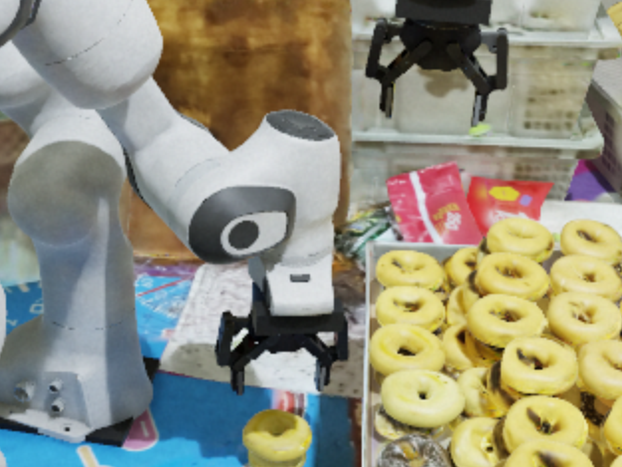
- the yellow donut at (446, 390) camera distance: 1.15 m
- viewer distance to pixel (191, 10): 1.60 m
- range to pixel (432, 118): 1.79 m
